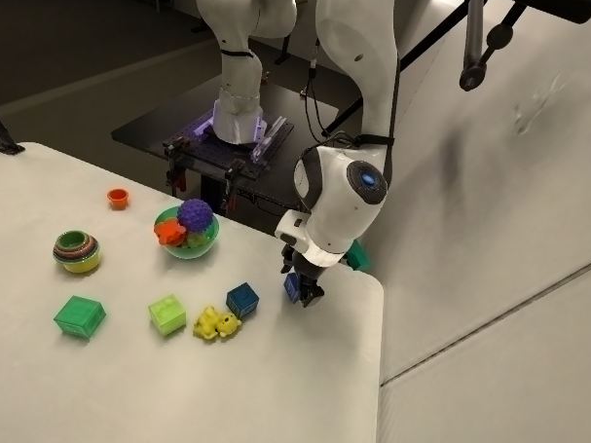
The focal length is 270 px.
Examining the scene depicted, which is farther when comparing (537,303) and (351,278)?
(351,278)

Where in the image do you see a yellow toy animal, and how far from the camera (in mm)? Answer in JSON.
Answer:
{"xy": [210, 322], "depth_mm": 576}

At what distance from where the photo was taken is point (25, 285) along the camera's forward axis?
0.559 meters

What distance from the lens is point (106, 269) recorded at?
2.071ft

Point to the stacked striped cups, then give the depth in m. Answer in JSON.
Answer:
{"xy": [95, 259], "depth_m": 0.619}

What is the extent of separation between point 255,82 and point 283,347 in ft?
2.332

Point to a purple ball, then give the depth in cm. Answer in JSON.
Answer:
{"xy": [202, 219], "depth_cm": 63.5}

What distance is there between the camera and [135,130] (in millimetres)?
869

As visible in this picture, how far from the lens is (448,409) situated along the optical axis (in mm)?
386

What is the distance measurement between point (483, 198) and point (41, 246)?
967mm

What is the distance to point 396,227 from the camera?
0.942m

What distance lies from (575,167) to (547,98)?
7.29 inches

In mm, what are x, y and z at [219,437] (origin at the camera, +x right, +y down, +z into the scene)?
(-137, 391, 460)

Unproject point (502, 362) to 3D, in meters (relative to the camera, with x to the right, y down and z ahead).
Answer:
(0.263, 0.181, 0.337)

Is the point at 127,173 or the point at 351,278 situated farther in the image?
the point at 127,173

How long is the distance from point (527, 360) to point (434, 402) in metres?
0.174

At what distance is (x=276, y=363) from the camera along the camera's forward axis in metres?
0.577

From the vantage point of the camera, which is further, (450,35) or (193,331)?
(450,35)

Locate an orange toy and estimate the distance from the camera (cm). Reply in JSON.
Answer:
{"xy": [172, 230], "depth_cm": 62.8}

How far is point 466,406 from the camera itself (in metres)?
0.358

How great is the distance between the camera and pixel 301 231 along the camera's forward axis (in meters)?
0.476
